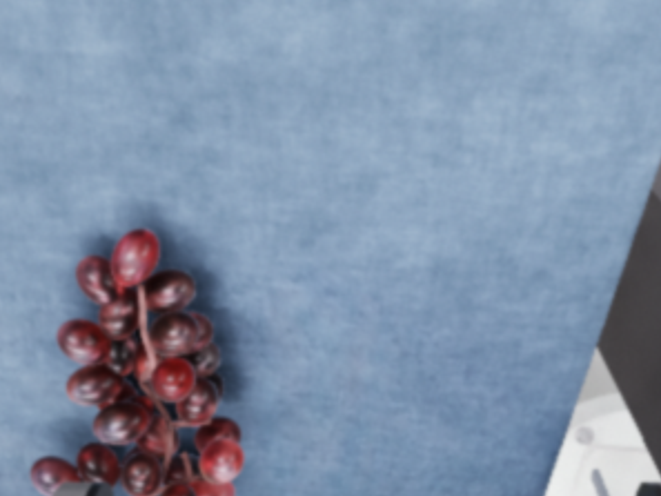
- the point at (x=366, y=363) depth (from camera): 32 cm.
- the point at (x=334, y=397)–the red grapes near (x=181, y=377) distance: 8 cm.
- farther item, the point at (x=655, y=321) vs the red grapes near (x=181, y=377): The point at (x=655, y=321).
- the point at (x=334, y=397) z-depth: 33 cm.
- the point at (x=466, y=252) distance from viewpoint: 29 cm.
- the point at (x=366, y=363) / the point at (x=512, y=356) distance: 7 cm.
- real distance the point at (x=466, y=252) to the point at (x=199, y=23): 14 cm.
